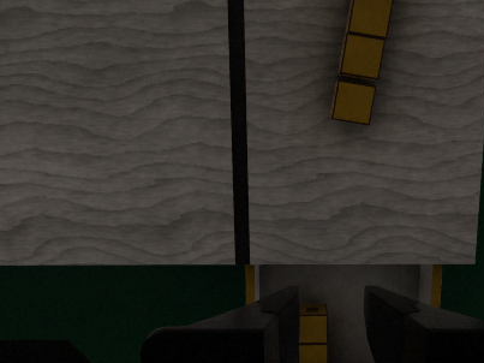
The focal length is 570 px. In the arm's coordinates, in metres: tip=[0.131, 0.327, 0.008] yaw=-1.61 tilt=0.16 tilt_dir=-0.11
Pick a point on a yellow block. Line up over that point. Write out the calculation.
Yellow block: pixel (310, 362)
Where the gripper would land: (324, 247)
Offset right in the image: about -0.007 m
Offset up in the image: about -0.051 m
Image right, in the arm's axes = (cos(yaw), sin(yaw)) = (cos(-1.61), sin(-1.61)) = (-0.039, -0.999)
Image up, in the arm's axes = (-sin(yaw), cos(yaw)) = (0.999, -0.039)
Move = offset right * image right + offset up * image up = -0.007 * (-0.039, -0.999) + (-0.051) * (0.999, -0.039) = (-0.051, 0.009) m
New position = tip + move = (0.131, 0.327) + (-0.051, 0.009) = (0.080, 0.336) m
Length of the move = sqrt((-0.051)^2 + 0.009^2) = 0.052 m
Already lined up (within 0.02 m)? 0.052 >= 0.02, so no
